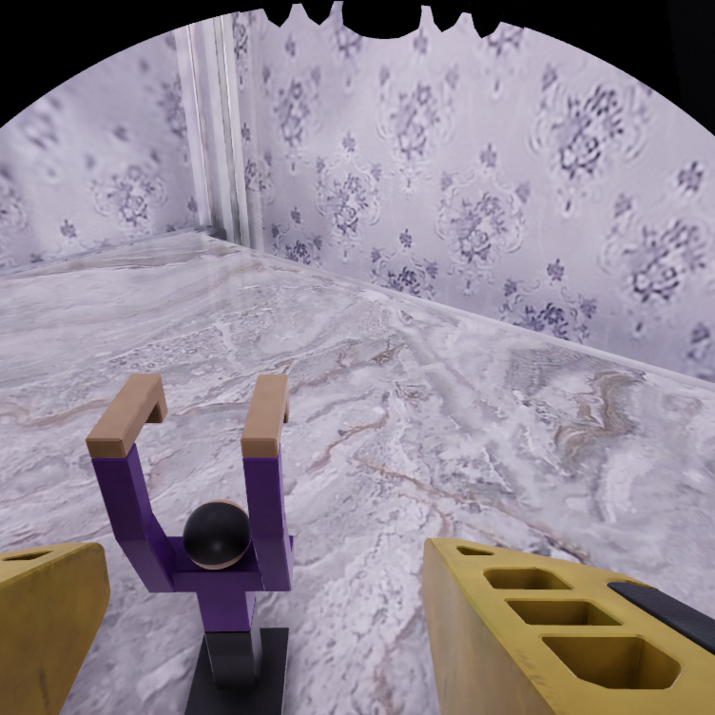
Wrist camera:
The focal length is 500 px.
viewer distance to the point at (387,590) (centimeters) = 13.3
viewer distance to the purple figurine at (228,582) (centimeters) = 9.0
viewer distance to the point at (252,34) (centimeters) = 40.3
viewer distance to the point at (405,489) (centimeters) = 16.7
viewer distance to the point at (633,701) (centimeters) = 3.9
